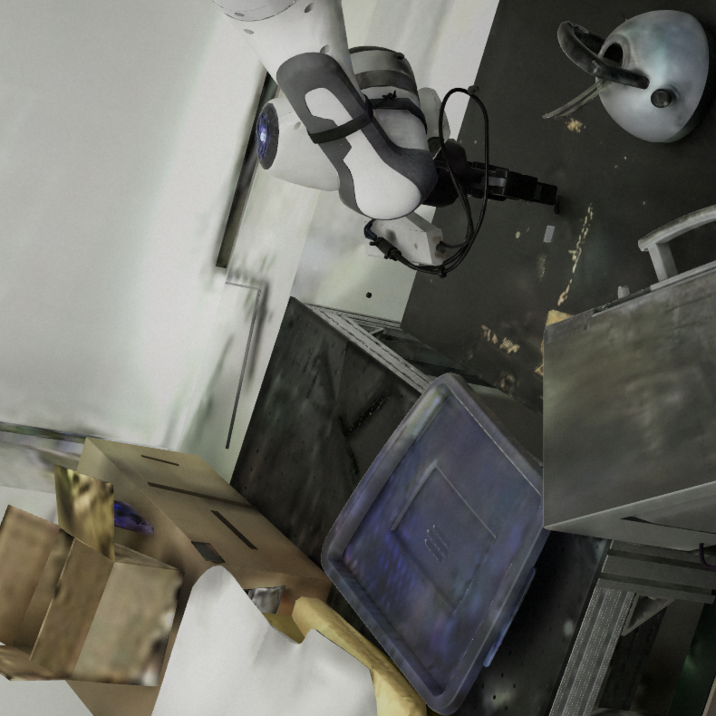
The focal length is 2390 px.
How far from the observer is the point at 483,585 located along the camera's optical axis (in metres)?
2.416

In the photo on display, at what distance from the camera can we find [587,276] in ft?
8.474

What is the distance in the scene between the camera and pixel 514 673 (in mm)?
2445

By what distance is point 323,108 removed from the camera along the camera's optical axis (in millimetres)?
2252

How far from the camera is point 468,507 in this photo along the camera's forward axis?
2.498 m

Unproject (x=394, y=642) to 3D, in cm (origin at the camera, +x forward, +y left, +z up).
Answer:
(250.2, -3.8, -29.7)

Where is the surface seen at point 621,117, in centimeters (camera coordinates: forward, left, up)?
(246.3, -27.2, 24.8)

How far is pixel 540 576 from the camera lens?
243.4 cm

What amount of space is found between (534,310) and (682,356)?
583mm

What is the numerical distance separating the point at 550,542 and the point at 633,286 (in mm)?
290

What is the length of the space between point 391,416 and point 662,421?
68.2 cm

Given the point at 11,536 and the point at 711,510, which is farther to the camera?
the point at 11,536

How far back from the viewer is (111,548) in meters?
2.731

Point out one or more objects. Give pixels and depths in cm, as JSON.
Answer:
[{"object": "grey kettle", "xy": [648, 104], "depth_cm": 243.3}, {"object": "open carton", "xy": [56, 572], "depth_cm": 286.8}, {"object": "blue grey bin lid", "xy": [402, 549], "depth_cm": 256.7}, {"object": "white sheet", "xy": [212, 701], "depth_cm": 265.1}]

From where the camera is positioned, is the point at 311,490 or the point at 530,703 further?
the point at 311,490

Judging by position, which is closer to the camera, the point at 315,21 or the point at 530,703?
the point at 315,21

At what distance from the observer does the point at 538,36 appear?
2.739m

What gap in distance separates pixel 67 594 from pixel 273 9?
81.5cm
